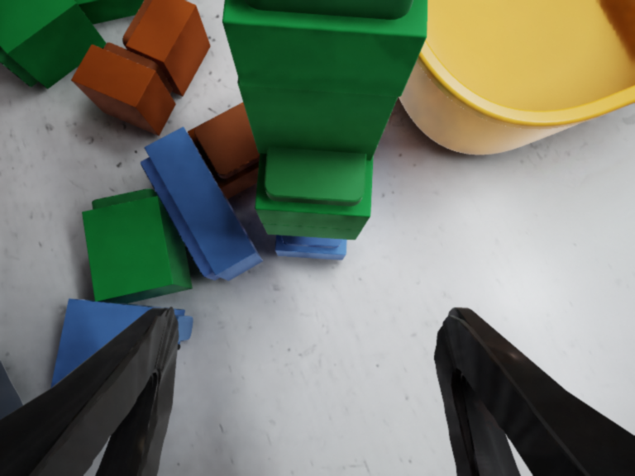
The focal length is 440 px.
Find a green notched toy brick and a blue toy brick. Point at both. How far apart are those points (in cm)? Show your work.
Green notched toy brick: pixel (357, 117), depth ≈ 9.7 cm
Blue toy brick: pixel (198, 211), depth ≈ 18.5 cm
Gap across the image ≈ 6.0 cm
Depth gap = 18.5 − 9.7 = 8.8 cm
Distance = √(gap across the image² + depth gap²) = √(6.0² + 8.8²) = 10.7 cm
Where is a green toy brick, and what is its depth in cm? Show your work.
Pixel: (336, 197)
Opposite edges: (257, 184), (372, 192)
Size in the image = √((372 − 257)² + (192 − 184)²) = 115 px
Real size ≈ 3.2 cm
Distance = focal length × real size ÷ size in the image = 440 × 3.2 ÷ 115 = 12.2 cm
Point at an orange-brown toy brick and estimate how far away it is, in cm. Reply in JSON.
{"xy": [172, 49], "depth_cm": 19.8}
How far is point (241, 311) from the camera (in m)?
0.21
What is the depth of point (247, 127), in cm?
20.0
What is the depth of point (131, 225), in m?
0.18
